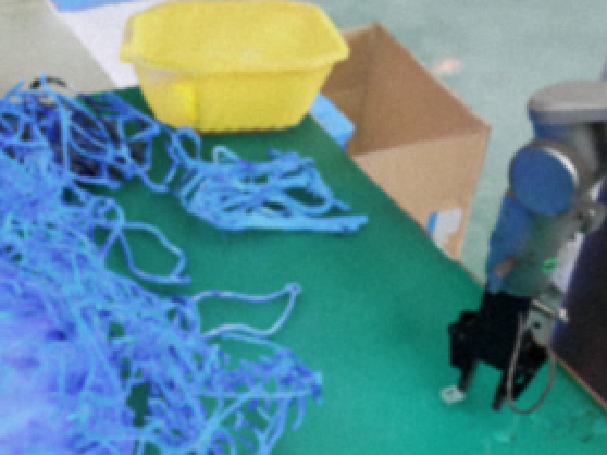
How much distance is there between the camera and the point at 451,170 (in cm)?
203.6

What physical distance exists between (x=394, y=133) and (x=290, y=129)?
3.308 feet

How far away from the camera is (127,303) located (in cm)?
87.9

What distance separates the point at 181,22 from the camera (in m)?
1.411

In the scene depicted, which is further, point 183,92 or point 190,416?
point 183,92

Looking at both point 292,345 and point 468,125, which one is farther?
point 468,125

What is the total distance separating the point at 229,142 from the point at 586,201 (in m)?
0.554

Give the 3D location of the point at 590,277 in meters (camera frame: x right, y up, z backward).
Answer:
(0.356, -0.062, -1.267)

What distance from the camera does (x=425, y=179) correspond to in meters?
2.012

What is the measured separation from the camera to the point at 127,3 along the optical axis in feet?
6.862

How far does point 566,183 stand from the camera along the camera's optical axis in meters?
0.763

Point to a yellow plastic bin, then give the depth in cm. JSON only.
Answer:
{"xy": [242, 40], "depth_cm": 145.1}

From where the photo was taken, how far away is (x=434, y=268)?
1.182 meters

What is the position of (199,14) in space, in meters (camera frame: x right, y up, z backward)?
(-0.140, 0.285, -1.405)

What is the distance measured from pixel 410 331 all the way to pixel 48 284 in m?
0.400

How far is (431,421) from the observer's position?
0.992 m

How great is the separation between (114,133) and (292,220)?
277 mm
